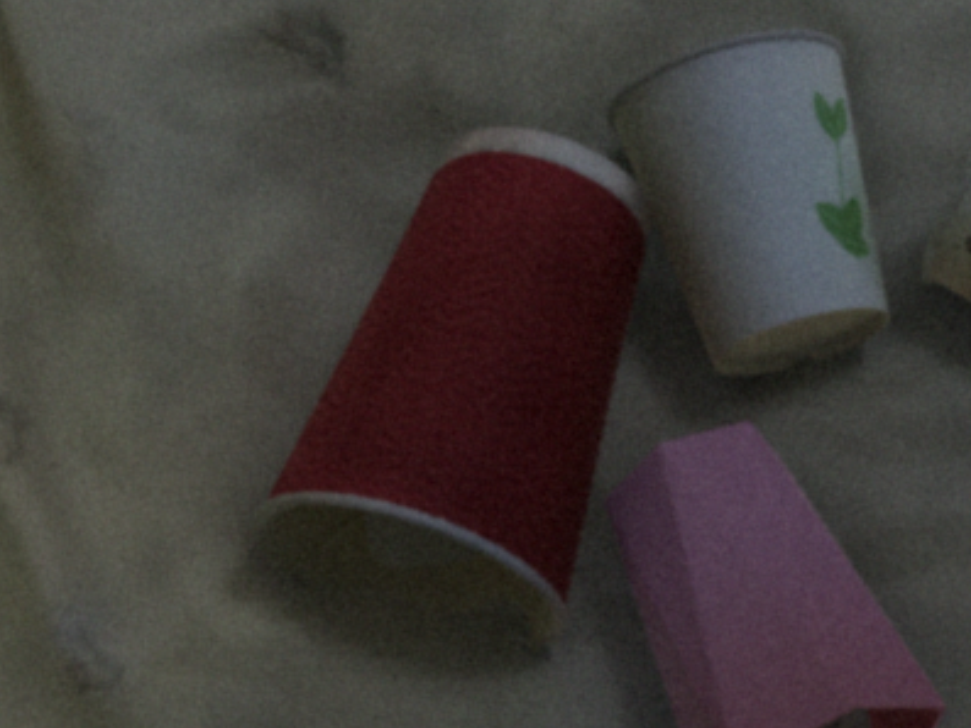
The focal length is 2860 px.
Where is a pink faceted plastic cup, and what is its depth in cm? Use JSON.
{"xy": [756, 641], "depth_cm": 75.2}
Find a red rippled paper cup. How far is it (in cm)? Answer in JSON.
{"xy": [497, 399], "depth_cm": 76.4}
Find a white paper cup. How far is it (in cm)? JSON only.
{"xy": [769, 296], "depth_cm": 79.7}
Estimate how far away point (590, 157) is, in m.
0.805
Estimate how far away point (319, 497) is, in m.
0.746
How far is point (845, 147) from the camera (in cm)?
81.6
